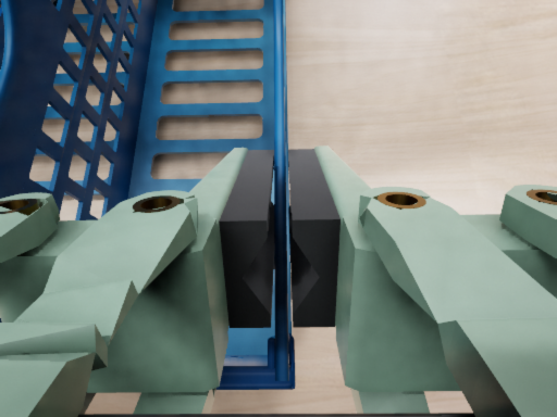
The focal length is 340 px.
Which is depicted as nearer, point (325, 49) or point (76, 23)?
point (76, 23)

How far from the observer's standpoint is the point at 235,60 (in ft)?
0.703

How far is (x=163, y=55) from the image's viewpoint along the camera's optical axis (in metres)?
0.209

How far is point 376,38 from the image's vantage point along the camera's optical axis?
0.217 metres

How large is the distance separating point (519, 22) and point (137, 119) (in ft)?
0.807

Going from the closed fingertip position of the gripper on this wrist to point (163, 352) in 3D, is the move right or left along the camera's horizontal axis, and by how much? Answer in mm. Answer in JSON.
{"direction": "left", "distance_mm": 17}

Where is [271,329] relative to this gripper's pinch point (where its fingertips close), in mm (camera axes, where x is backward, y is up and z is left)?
(-55, -62, 4)

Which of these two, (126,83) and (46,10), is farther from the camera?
(126,83)

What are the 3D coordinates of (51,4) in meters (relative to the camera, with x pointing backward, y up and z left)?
(-0.121, 0.072, 0.080)

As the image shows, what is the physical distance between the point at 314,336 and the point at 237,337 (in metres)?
0.036

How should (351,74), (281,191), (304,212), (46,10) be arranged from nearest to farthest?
1. (304,212)
2. (281,191)
3. (46,10)
4. (351,74)

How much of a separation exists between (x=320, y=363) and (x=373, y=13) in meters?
0.215

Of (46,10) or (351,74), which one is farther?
(351,74)

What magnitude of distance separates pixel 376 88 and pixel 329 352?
5.94 inches

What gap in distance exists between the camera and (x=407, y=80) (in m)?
0.206

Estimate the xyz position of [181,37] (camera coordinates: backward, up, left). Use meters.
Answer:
(-0.222, 0.111, 0.063)

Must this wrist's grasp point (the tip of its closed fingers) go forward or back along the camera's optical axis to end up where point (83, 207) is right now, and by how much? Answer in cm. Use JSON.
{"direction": "forward", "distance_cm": 3.8}

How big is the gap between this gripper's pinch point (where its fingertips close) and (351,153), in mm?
101

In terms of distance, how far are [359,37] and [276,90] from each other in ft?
0.503

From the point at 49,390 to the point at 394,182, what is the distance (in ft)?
0.600

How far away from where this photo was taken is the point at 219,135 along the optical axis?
0.645 ft

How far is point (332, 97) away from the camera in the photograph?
20.3cm

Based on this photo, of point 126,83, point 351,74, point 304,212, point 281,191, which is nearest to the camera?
point 304,212

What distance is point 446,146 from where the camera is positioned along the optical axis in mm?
191

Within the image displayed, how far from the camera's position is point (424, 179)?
184 mm

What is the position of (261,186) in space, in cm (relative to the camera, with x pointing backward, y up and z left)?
(-6.8, 0.4, 0.3)

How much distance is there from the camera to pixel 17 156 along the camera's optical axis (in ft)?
0.344
